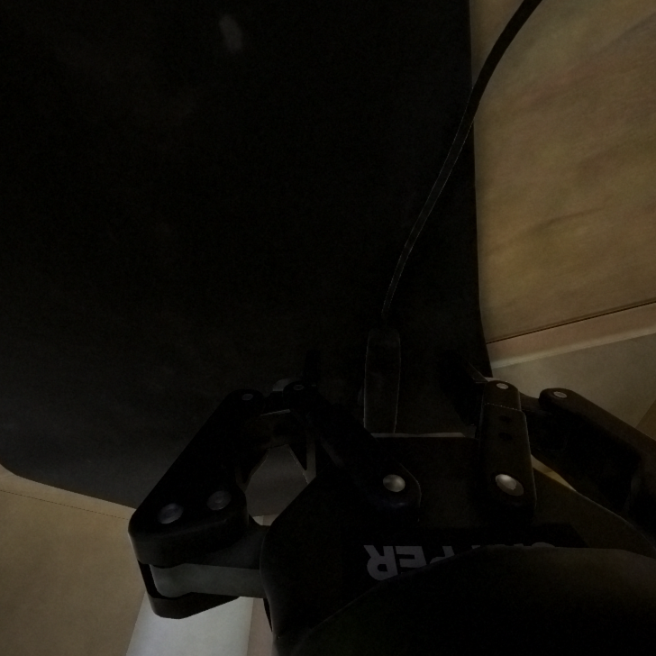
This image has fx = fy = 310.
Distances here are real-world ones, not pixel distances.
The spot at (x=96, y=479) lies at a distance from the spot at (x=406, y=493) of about 339 millimetres.
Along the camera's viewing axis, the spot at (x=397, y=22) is 80 millimetres out.
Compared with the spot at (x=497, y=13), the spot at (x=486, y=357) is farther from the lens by 80 millimetres.
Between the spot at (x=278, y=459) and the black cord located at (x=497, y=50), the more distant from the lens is the spot at (x=278, y=459).
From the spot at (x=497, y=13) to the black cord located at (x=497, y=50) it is 32 millimetres.
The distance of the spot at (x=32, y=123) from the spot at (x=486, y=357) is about 202 millimetres.
